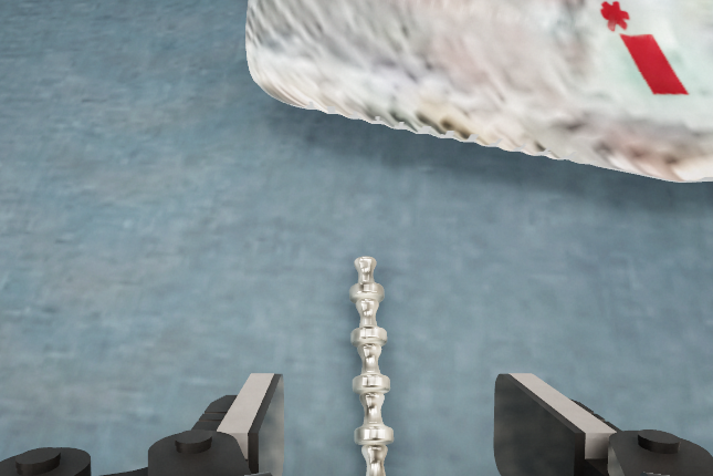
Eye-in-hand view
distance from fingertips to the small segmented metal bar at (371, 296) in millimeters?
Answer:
70 mm.
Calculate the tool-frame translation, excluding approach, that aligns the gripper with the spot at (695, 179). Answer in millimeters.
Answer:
117 mm right, then 59 mm up.
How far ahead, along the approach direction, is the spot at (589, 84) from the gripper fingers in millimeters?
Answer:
61 mm.
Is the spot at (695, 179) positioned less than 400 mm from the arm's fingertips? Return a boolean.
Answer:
True
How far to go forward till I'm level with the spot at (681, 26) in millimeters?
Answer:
55 mm.
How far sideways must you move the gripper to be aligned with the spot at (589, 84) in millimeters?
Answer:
69 mm right.
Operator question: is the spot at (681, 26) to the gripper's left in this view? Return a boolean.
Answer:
False
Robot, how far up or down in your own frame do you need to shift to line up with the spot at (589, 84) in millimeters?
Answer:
88 mm up.
